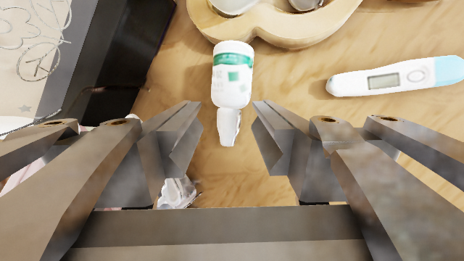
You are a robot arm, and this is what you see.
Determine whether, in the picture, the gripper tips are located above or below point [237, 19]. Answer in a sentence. The gripper tips appear below point [237, 19] in the picture.
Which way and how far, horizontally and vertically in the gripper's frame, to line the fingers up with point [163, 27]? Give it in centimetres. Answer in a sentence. The alignment correction needed for point [163, 27] in the gripper's own frame is 6.0 centimeters to the left and 6.8 centimeters up.
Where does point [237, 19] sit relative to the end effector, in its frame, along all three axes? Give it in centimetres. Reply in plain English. Roughly 0.9 centimeters to the right, 6.8 centimeters up and 3.3 centimeters forward.
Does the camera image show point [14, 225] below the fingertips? Yes.
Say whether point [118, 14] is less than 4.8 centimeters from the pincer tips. No
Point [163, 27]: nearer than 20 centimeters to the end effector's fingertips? Yes
